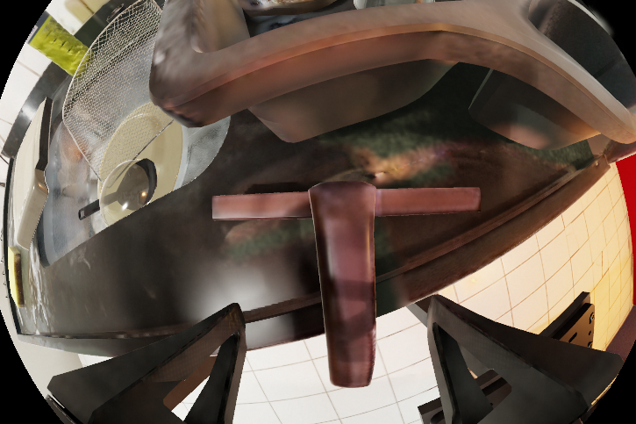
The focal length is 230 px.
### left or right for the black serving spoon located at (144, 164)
Left!

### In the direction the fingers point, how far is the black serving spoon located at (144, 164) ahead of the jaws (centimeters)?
16.9 centimetres in the pointing direction.

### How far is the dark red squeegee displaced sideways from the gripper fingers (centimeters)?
That's 0.8 centimetres right.

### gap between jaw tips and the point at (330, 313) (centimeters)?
It's 1.6 centimetres.

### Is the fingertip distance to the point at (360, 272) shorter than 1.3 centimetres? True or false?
false

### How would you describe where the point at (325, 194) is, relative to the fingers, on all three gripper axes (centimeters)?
You'd move 0.4 centimetres left, 4.3 centimetres up and 3.2 centimetres forward.

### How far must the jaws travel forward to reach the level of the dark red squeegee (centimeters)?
1.9 centimetres in the pointing direction.

